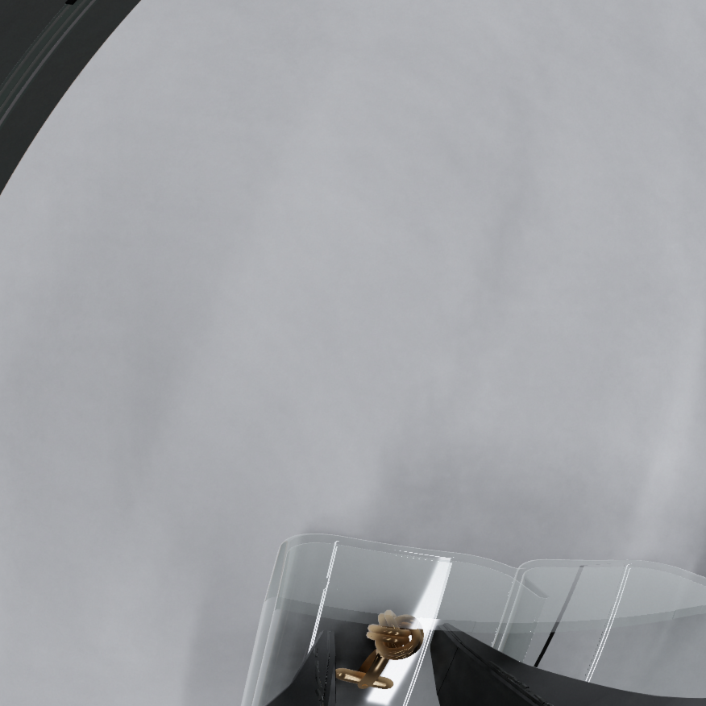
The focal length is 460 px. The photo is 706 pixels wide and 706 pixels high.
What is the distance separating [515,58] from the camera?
131 mm

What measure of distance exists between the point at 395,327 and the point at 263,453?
0.047m

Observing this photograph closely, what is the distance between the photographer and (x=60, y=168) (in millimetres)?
115

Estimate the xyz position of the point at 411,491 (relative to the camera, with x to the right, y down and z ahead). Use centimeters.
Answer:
(1.5, 3.6, 11.5)

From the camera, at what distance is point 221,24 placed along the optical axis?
0.124 meters

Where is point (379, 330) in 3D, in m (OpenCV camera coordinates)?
(0.007, -0.006, 0.118)

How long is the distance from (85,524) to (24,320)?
0.062 meters

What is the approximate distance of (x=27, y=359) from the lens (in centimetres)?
10.9

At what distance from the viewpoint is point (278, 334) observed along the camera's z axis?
0.116 m

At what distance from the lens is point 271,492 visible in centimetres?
11.2

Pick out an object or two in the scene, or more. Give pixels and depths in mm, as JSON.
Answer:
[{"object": "bronze cufflink", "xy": [391, 640], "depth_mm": 95}]

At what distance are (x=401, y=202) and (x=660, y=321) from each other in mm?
93

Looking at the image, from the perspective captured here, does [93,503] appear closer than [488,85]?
Yes

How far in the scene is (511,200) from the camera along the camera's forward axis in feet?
0.410

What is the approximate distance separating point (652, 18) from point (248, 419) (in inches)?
9.71

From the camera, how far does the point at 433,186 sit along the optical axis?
12.3cm
